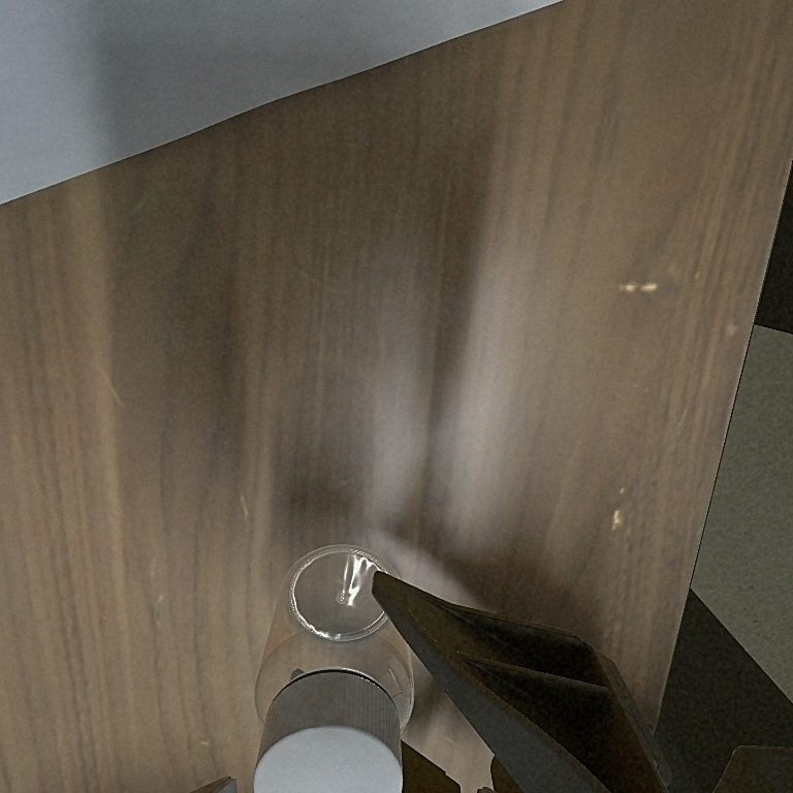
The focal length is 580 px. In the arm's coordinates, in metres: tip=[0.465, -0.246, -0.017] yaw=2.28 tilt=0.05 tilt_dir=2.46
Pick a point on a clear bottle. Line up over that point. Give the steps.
Clear bottle: at (346, 626)
Where the gripper would land: (357, 784)
Error right in the picture ≈ -0.004 m
Error up in the picture ≈ 0.022 m
Picture right, in the arm's axes = (cos(yaw), sin(yaw)) = (cos(2.28), sin(2.28)) = (-0.651, 0.759)
Picture up, in the arm's axes = (-sin(yaw), cos(yaw)) = (-0.759, -0.651)
Move = error right × picture right + error up × picture up = -0.004 × (-0.651, 0.759) + 0.022 × (-0.759, -0.651) = (-0.014, -0.017) m
Target = tip + move = (0.465, -0.246) + (-0.014, -0.017) = (0.451, -0.263) m
Length of the move = √((-0.014)² + (-0.017)²) = 0.022 m
Lined up before the move (within 0.02 m)? 0.022 ≥ 0.02, so no
